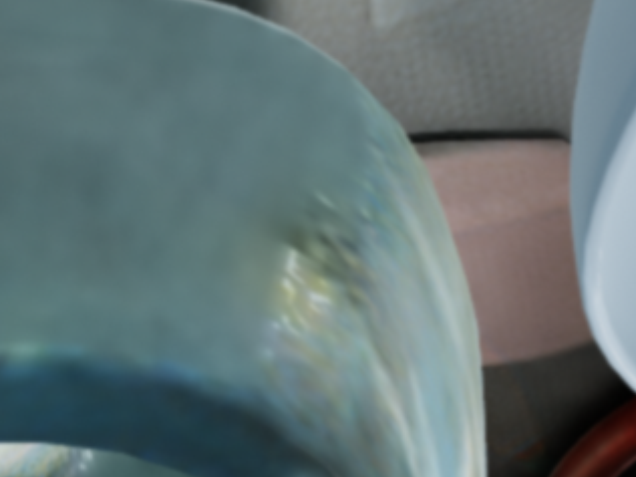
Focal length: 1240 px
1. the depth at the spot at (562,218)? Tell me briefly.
Looks like 21.3 cm.
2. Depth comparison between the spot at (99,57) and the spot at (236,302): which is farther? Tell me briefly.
Farther: the spot at (99,57)
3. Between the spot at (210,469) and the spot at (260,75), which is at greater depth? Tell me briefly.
Probably the spot at (260,75).
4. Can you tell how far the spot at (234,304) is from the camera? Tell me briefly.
Somewhere near 9.7 cm.
